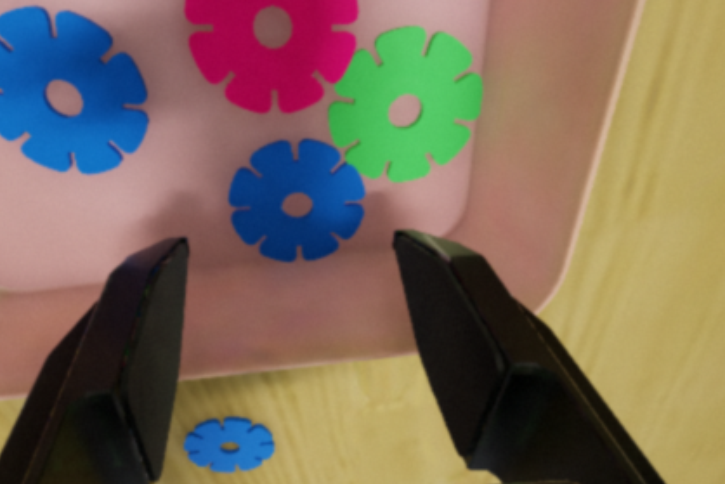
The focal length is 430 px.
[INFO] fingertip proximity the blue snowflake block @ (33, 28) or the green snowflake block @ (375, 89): the green snowflake block
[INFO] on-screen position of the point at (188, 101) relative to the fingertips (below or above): above
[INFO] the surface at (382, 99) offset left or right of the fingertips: 2.5 cm to the right
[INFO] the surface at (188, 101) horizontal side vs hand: left
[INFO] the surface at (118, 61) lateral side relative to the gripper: left
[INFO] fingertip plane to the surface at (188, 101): 2.7 cm
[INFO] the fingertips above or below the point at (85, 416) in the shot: above
